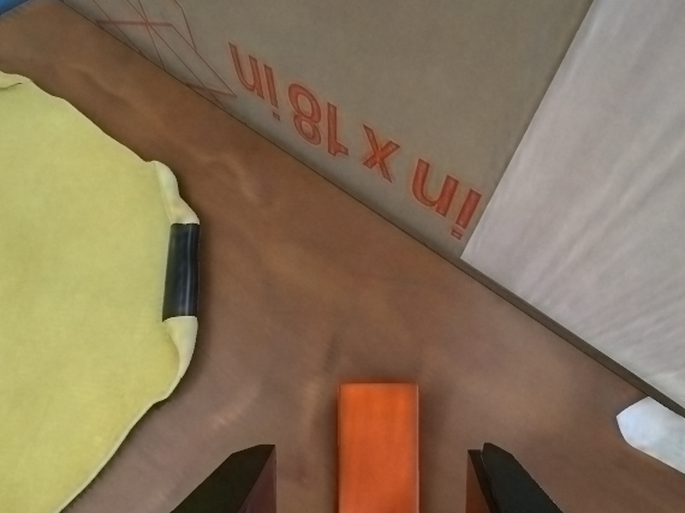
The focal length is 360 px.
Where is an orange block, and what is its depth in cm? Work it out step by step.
Position in the image: (383, 484)
Edge pixels: (339, 470), (418, 469)
Size in pixels = sqrt((418 - 339)^2 + (470 - 469)^2) = 79 px
Physical size ≈ 2.9 cm
Distance = focal length * physical size / size in pixels = 360 * 2.9 / 79 = 13.2 cm
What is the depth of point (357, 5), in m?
0.119
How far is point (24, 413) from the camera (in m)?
0.149
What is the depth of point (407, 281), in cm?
17.4
